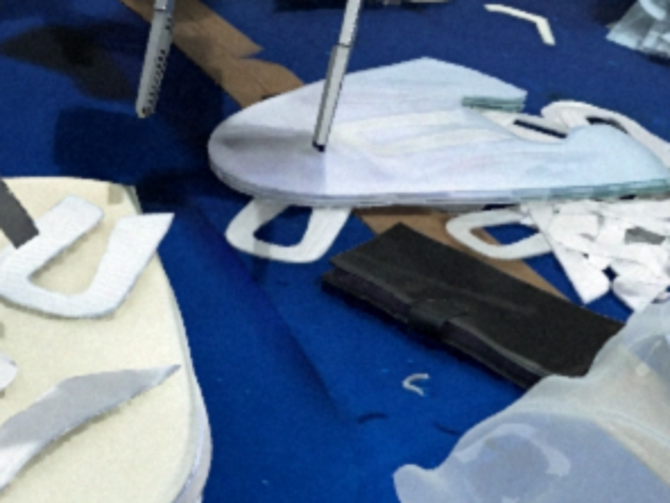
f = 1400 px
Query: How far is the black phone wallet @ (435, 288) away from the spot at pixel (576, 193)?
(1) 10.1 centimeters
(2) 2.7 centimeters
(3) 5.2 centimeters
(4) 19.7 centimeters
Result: 4
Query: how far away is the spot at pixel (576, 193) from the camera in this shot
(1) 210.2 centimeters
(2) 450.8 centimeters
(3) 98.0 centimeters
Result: 3
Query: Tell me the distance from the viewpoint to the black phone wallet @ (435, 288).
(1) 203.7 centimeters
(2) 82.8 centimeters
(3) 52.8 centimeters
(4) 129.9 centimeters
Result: 2
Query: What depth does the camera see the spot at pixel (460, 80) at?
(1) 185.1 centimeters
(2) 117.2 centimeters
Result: 2
